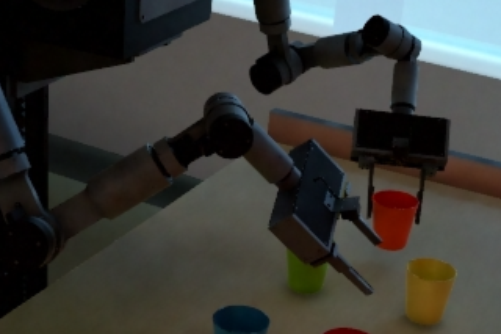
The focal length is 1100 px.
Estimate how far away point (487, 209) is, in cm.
209.6
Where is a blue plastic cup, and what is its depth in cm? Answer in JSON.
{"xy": [249, 322], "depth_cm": 150.0}
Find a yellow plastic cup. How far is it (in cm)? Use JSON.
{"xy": [434, 281], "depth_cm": 161.8}
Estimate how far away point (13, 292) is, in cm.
195.8
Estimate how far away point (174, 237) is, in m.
1.855
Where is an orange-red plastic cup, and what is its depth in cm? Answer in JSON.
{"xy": [389, 217], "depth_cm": 177.9}
